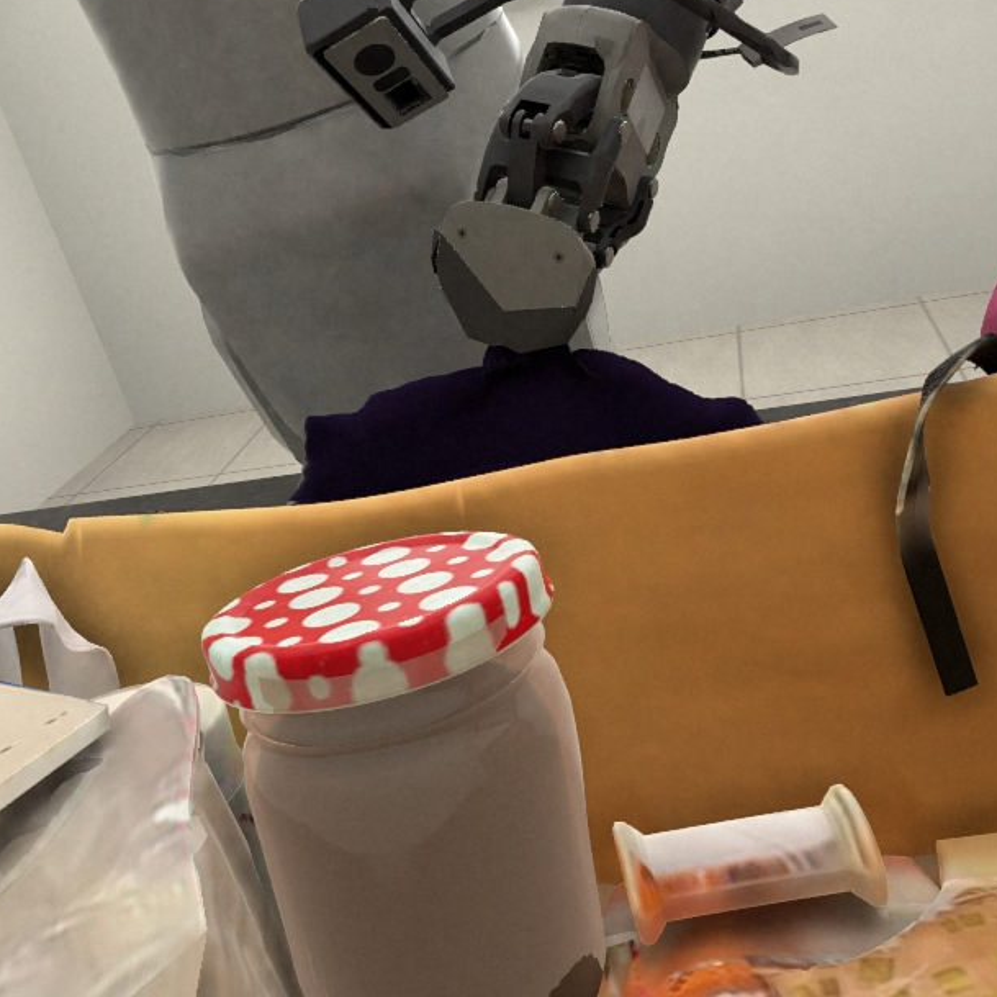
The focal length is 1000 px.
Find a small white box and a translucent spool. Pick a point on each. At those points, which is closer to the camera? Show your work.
Small white box: pixel (12, 740), depth ≈ 15.5 cm
Translucent spool: pixel (840, 830), depth ≈ 18.3 cm
Depths: 15.5 < 18.3
Closer to the camera: small white box
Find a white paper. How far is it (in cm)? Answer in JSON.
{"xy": [94, 678], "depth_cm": 22.5}
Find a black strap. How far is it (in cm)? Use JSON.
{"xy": [955, 672], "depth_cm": 20.6}
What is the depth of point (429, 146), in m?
0.507
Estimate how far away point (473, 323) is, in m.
0.374
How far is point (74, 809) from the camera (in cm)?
15.2
